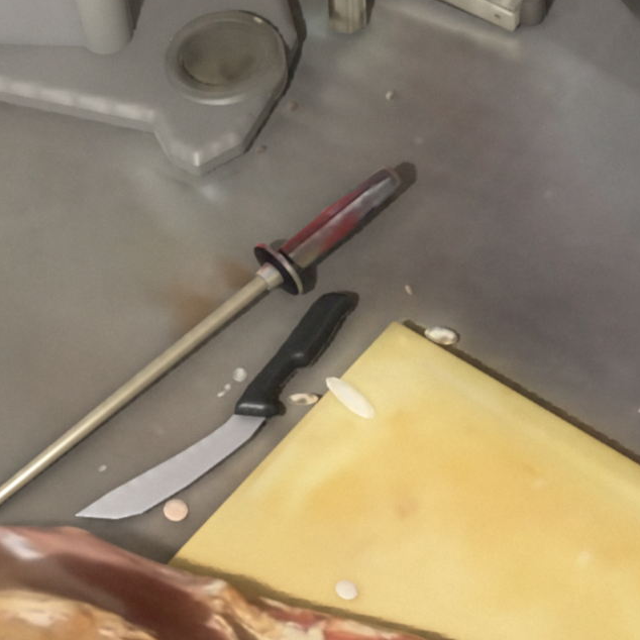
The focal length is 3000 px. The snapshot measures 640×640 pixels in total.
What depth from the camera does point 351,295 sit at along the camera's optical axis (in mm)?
2366

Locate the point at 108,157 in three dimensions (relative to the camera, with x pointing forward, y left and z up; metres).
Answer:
(2.472, 0.174, 0.133)

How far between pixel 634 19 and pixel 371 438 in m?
0.48

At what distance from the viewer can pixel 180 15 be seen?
2.52 metres

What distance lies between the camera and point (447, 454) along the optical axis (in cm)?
224.0

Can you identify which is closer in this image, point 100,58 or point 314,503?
point 314,503

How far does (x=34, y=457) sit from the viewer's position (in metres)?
2.30

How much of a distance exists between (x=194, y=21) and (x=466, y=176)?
268 mm

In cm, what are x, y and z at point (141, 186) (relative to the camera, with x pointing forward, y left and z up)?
(245.1, 14.5, 10.9)

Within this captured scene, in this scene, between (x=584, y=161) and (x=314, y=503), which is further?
(x=584, y=161)

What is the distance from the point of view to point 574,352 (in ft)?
7.59

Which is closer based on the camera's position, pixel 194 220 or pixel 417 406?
pixel 417 406

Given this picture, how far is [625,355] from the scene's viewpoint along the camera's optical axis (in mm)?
2309

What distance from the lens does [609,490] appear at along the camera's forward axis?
220.9 centimetres

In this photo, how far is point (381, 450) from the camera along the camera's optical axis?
2247mm

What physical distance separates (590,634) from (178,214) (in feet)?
1.72

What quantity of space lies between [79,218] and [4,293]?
92mm
